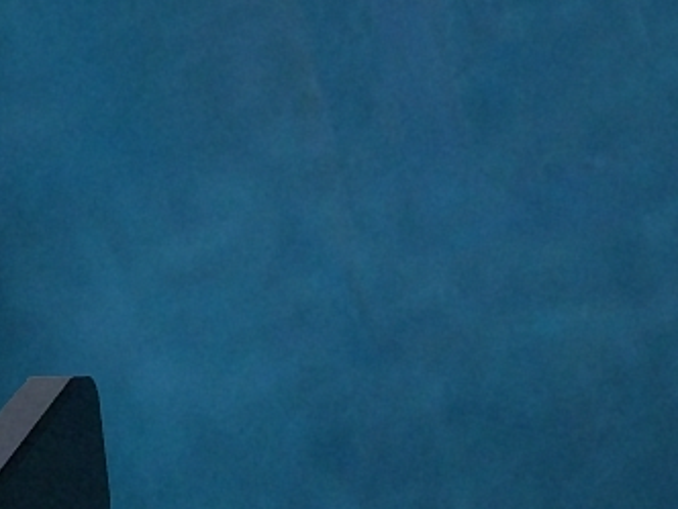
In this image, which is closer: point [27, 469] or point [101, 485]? Measured from the camera, the closer of point [27, 469] and point [101, 485] is point [27, 469].
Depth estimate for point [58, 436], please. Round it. Point [58, 436] appears at a camera distance of 14 cm.
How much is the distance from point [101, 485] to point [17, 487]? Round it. From point [101, 485] to point [17, 487] it is 3 cm.
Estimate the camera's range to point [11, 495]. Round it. The distance between the camera and point [11, 495] comes out to 12 cm.
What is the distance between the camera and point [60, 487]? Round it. From the lens, point [60, 487] is about 14 cm away.
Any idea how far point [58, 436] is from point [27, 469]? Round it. The 3D distance between point [58, 436] and point [27, 469] comes to 1 cm.
